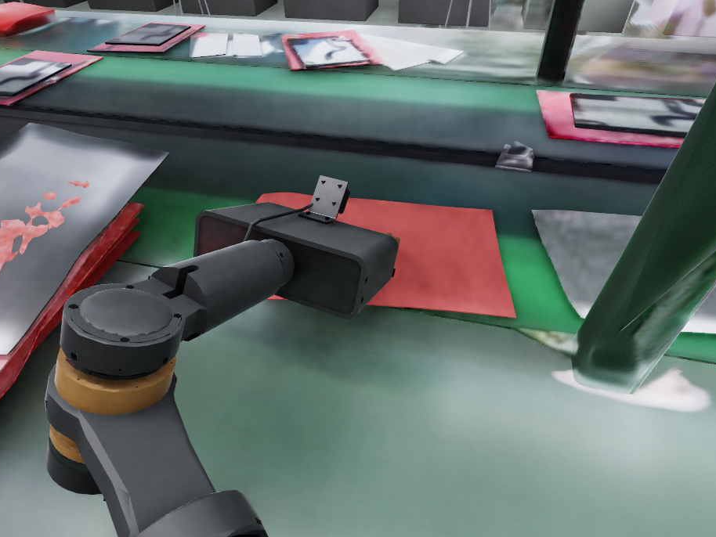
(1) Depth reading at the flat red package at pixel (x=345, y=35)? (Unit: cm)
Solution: 111.3 centimeters.
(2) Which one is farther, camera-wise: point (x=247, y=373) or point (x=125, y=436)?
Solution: Point (x=247, y=373).
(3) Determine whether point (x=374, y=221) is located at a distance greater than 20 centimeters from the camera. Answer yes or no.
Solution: Yes.
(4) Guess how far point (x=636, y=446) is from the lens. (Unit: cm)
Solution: 31.9 centimeters.
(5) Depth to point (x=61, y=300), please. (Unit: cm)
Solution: 39.3 centimeters.
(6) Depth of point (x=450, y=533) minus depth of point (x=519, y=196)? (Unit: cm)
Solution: -28.4 centimeters.
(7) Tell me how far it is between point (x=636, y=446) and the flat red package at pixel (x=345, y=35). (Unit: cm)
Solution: 109.4 centimeters.
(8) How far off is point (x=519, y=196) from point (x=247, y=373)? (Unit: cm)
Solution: 39.9 centimeters.
